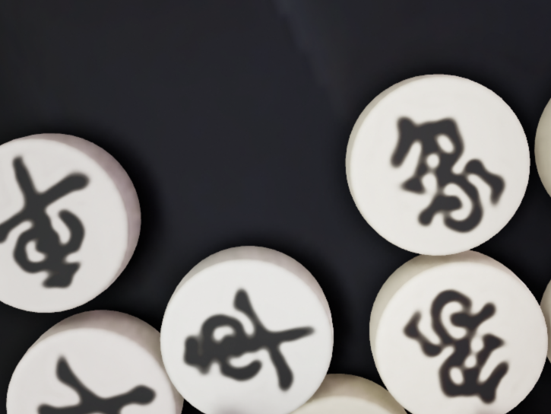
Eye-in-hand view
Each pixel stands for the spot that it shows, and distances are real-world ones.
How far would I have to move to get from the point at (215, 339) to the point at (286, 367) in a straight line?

1.2 centimetres

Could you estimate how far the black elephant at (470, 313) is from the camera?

11.8 centimetres

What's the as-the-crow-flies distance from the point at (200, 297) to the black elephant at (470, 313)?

4.1 centimetres

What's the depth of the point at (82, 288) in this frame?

11.9 centimetres

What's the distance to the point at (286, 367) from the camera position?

12.0 centimetres

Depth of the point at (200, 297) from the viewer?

11.9 centimetres

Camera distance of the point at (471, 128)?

11.3 centimetres

